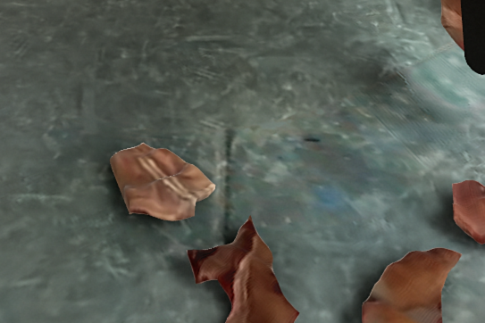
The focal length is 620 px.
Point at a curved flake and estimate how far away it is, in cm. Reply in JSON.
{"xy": [404, 317], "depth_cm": 14.0}
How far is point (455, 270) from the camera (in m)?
0.155
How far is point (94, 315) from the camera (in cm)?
14.3
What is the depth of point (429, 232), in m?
0.161
